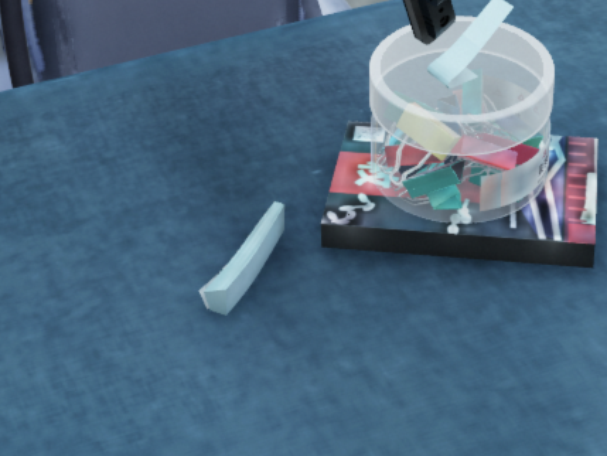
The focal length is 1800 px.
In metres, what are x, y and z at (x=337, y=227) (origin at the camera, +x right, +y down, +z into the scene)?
(0.018, 0.000, 0.980)

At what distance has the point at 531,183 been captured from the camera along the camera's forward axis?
0.976 m

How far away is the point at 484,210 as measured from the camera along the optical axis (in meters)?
0.969

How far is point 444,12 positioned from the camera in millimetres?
879

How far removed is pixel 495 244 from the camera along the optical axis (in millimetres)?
970

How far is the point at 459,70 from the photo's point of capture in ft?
3.123

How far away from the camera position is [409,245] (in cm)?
98.0

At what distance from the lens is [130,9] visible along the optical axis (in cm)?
130.9

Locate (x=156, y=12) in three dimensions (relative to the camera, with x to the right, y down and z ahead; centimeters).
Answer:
(-10.8, -15.9, 131.9)

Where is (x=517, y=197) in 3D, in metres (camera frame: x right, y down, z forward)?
(0.115, -0.016, 0.973)

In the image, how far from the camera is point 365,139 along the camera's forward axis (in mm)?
1039

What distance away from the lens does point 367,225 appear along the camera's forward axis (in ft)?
3.207
